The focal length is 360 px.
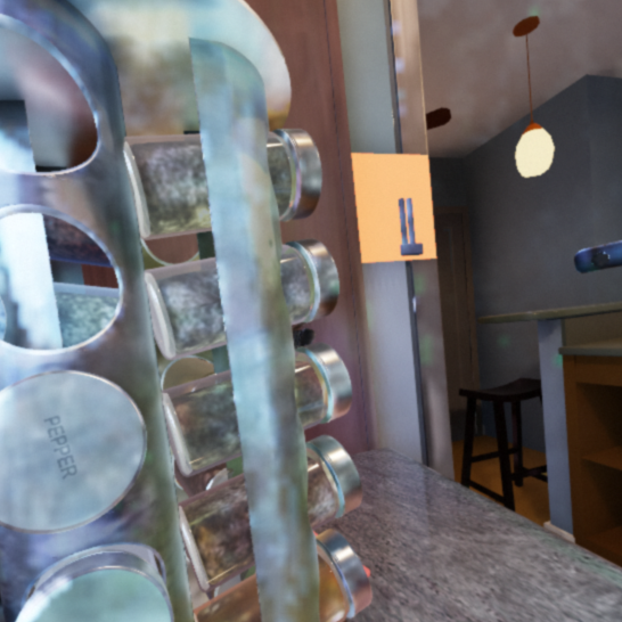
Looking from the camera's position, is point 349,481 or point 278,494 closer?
point 278,494

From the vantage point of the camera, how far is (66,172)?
0.407ft

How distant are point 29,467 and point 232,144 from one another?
0.14 meters

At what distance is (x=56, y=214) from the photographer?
0.12 metres

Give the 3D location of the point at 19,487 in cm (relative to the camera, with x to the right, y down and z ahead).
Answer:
(-7.7, 4.7, 8.4)

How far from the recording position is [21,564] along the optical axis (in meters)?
0.10

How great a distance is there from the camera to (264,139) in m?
0.18

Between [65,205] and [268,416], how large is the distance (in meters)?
0.11

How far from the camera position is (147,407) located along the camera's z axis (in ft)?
0.45

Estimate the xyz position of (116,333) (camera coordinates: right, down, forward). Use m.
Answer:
(-0.072, 0.011, 0.128)

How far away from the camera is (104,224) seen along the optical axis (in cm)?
13.3

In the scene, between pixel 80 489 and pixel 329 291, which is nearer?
pixel 80 489

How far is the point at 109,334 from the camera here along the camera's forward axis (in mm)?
125

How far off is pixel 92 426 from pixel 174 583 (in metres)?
0.09

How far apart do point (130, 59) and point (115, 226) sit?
7.7cm

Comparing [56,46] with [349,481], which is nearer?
[56,46]

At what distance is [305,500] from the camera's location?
6.51 inches

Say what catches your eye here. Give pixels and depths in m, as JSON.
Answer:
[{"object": "spice jar", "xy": [13, 467], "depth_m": 0.085}]
